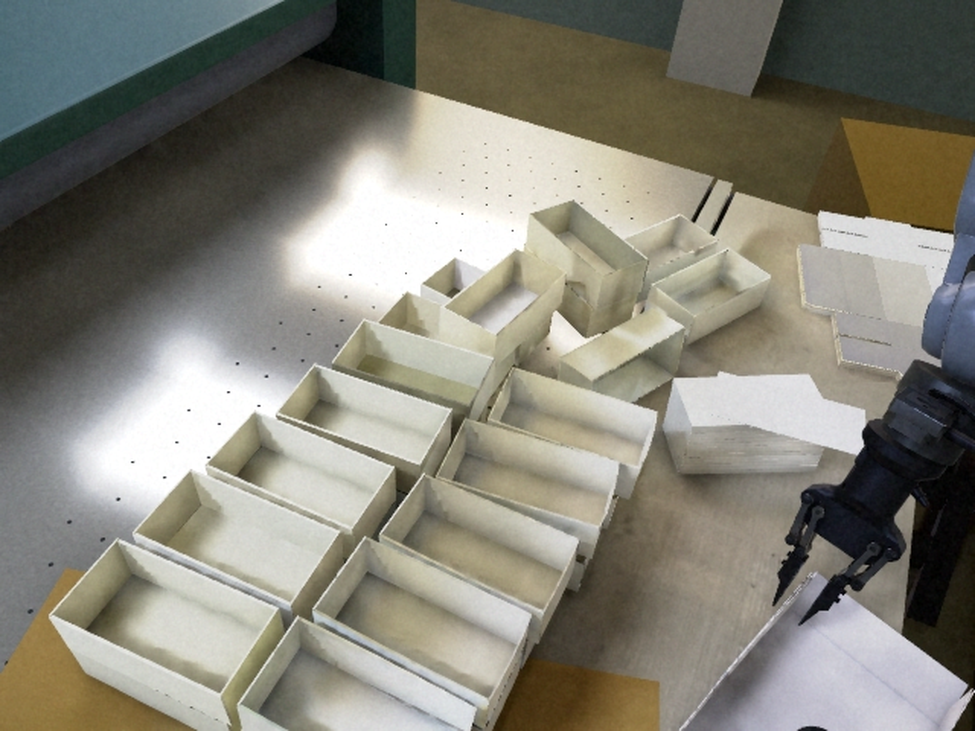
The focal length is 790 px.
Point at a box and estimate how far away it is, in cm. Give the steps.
Location: (533, 549)
Edge pixels: (396, 510), (562, 593)
Span in pixels = sqrt((562 - 396)^2 + (593 - 510)^2) = 186 px
Physical span ≈ 16.2 cm
Depth = focal length * physical span / span in pixels = 790 * 16.2 / 186 = 68.8 cm
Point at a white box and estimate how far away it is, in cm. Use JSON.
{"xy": [139, 593], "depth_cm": 67.4}
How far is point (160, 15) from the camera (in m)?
1.092
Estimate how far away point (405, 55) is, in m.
1.588
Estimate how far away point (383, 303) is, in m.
1.052
